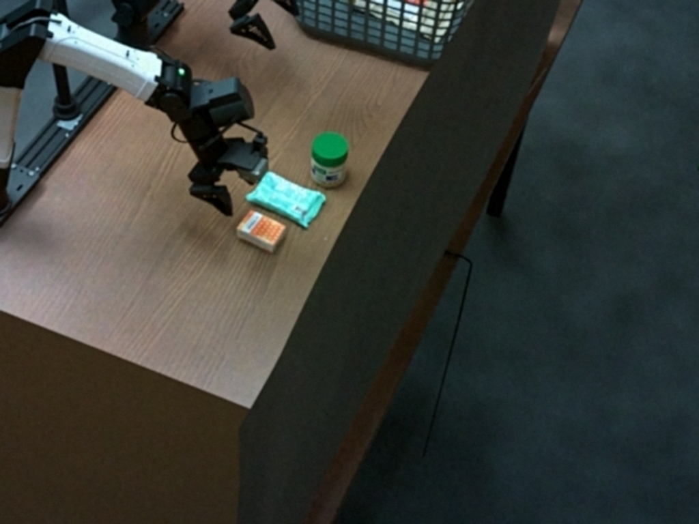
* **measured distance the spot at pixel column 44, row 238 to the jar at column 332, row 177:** 0.53 m
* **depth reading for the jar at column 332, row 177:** 2.02 m
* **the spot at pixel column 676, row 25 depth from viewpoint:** 3.56 m
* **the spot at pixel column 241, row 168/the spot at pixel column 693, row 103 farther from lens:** The spot at pixel column 693, row 103
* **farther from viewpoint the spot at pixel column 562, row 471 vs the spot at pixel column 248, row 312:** The spot at pixel column 562, row 471
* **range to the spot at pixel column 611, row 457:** 2.58 m
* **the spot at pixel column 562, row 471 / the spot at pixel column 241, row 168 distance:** 1.20 m
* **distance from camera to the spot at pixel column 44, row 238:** 1.93 m
